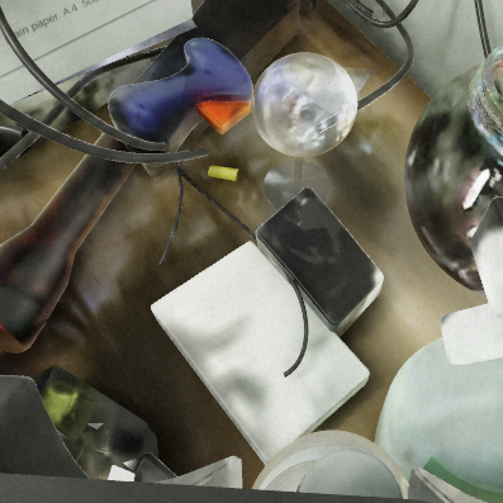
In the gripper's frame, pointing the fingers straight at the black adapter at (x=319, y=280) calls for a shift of 0.013 m left and 0.063 m down.
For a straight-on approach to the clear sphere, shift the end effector 0.017 m left and 0.031 m up.
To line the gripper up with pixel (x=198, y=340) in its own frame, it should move 0.086 m left and 0.090 m down.
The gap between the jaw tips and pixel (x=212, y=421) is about 0.208 m.
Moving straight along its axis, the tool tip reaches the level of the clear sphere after 0.224 m.
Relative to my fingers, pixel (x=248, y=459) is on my left.
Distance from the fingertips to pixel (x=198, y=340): 0.208 m.
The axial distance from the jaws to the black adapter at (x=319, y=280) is 0.196 m.
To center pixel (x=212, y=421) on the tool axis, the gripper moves 0.075 m left and 0.132 m down.
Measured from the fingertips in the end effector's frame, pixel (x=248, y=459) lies 0.051 m left, 0.144 m down and 0.127 m forward.
